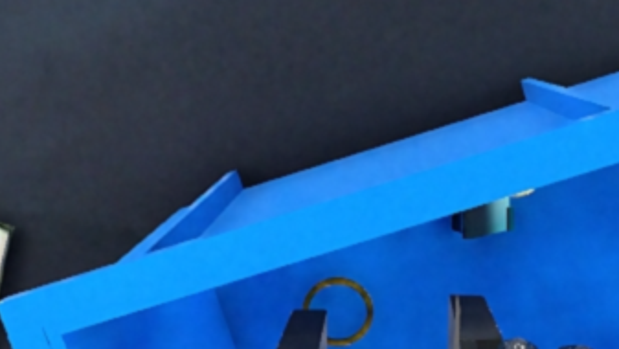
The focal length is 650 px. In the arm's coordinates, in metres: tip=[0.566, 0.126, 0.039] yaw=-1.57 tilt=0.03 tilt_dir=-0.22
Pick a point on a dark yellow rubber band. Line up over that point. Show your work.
Dark yellow rubber band: at (357, 337)
Where the gripper would land: (386, 258)
Gap right in the image ≈ -0.008 m
Gap up in the image ≈ -0.022 m
Image right, in the arm's axes = (cos(yaw), sin(yaw)) = (cos(-1.57), sin(-1.57)) = (0.001, -1.000)
Image up, in the arm's axes = (-sin(yaw), cos(yaw)) = (1.000, 0.001)
Move = gap right · image right + gap up · image up = -0.008 · (0.001, -1.000) + (-0.022) · (1.000, 0.001) = (-0.022, 0.008) m
Target = tip + move = (0.566, 0.126) + (-0.022, 0.008) = (0.544, 0.134) m
Length of the move = √((-0.022)² + 0.008²) = 0.023 m
Lined up to begin with (within 0.02 m)? 0.023 ≥ 0.02, so no
